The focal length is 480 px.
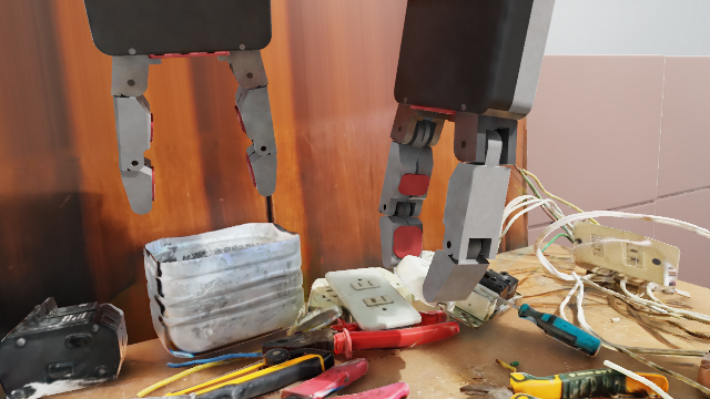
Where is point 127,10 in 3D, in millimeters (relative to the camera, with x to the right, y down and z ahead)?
(-180, -149, 376)

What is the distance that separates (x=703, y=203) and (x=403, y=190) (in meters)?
1.317

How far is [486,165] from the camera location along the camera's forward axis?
1.156ft

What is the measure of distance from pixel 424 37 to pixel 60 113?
1.323 ft

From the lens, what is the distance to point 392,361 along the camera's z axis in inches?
18.20

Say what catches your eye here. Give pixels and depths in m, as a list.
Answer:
- red handled pliers (434,321): 0.530 m
- red-handled wire stripper (341,376): 0.422 m
- whitish plastic container (206,303): 0.476 m
- white outlet plate (372,300): 0.529 m

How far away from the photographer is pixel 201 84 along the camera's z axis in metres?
0.588

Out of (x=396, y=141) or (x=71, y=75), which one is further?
(x=71, y=75)

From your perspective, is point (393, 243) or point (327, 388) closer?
point (327, 388)

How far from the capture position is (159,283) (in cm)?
47.3

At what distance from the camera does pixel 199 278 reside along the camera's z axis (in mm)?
471

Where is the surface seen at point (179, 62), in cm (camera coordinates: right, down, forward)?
(-21.1, -16.4, 57.3)

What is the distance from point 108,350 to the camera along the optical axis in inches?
17.44

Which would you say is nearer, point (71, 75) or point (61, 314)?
point (61, 314)

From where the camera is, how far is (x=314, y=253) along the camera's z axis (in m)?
0.682

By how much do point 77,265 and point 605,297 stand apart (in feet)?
2.064

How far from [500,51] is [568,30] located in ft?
5.200

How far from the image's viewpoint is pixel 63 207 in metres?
0.540
